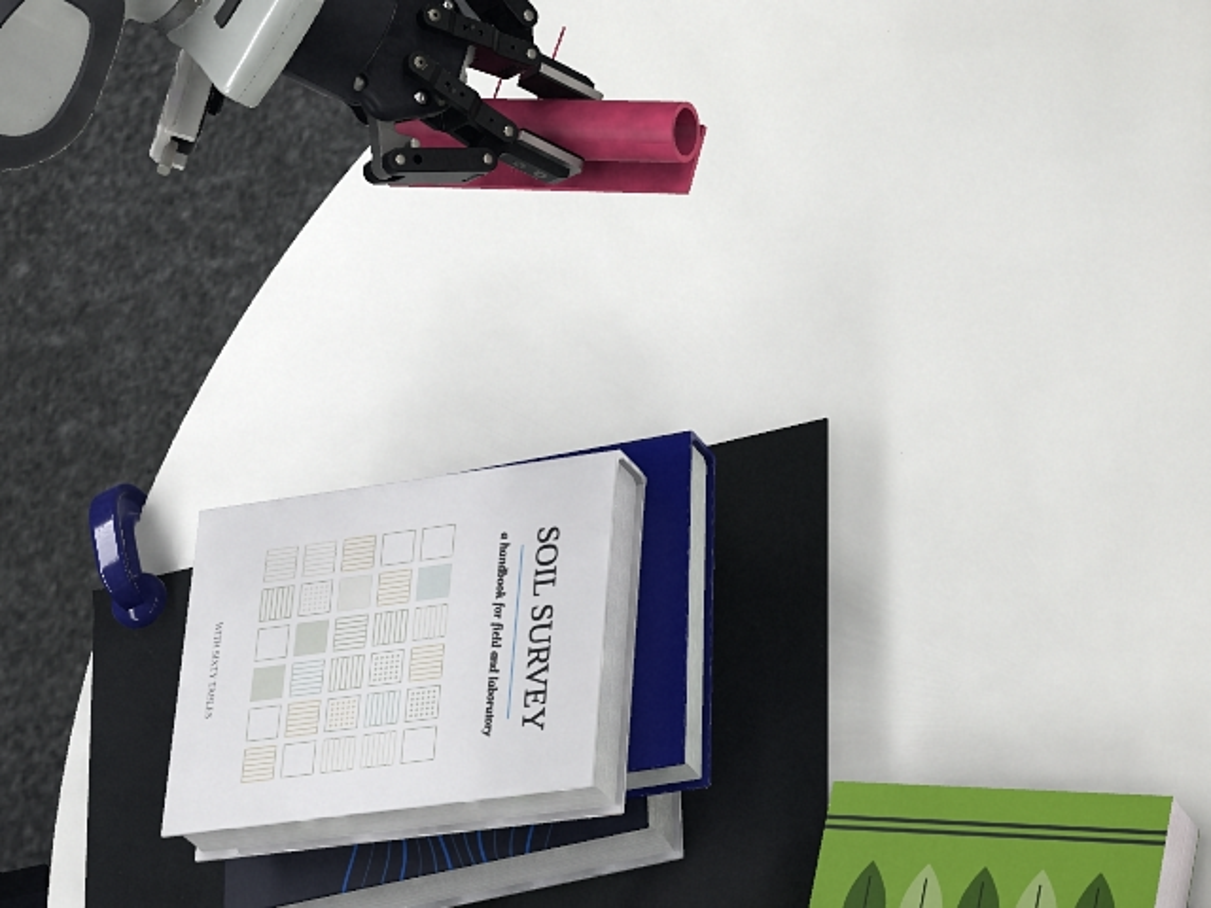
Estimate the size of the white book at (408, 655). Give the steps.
Physical span ~ 23.8 cm
Edge pixels: (180, 681), (635, 630)
Span in pixels = sqrt((635 - 180)**2 + (681 - 630)**2) = 458 px
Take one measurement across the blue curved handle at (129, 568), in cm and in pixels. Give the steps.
Physical span ~ 8.0 cm
Edge pixels: (113, 488), (141, 627)
Span in pixels = sqrt((141 - 113)**2 + (627 - 488)**2) = 142 px
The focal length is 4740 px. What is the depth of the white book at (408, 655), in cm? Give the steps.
Distance = focal length * physical span / span in pixels = 4740 * 23.8 / 458 = 246.3 cm
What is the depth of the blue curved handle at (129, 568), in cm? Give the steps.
Distance = focal length * physical span / span in pixels = 4740 * 8.0 / 142 = 267.0 cm
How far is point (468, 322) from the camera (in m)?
2.555
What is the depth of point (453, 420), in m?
2.531
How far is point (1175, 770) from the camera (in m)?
2.266
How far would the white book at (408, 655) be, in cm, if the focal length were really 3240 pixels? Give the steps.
Distance = focal length * physical span / span in pixels = 3240 * 23.8 / 458 = 168.4 cm
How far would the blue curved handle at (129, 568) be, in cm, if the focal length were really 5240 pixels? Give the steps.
Distance = focal length * physical span / span in pixels = 5240 * 8.0 / 142 = 295.2 cm
